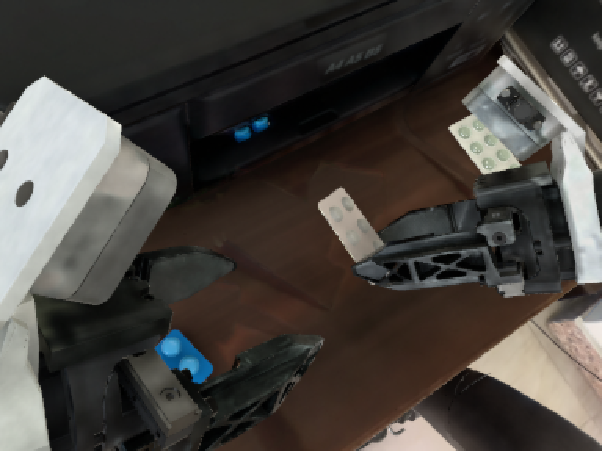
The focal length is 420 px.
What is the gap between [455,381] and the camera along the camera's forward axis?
1.793 ft

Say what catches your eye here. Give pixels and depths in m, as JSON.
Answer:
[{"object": "white tablet strip", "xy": [342, 207], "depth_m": 0.272}]

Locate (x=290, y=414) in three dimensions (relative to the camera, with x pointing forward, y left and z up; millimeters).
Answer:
(297, 8, -135)

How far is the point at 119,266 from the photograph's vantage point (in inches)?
4.05

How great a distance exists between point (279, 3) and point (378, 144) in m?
0.202

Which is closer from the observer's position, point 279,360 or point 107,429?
point 107,429

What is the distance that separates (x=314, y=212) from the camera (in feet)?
1.158

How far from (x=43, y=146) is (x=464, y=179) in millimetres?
369

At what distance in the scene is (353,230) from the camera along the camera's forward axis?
26.0cm

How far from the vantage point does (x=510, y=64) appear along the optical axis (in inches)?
7.38

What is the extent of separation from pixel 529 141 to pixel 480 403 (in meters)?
0.405

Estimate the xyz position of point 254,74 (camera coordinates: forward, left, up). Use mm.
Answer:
(230, 26, 84)

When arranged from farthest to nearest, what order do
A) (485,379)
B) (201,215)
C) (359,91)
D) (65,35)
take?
(485,379) > (359,91) > (201,215) > (65,35)

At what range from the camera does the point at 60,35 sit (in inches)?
7.01

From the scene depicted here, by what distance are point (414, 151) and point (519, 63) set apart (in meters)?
0.152

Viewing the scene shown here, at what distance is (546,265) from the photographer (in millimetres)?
204

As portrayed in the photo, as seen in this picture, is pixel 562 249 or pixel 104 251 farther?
pixel 562 249

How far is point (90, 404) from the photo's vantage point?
0.113 m
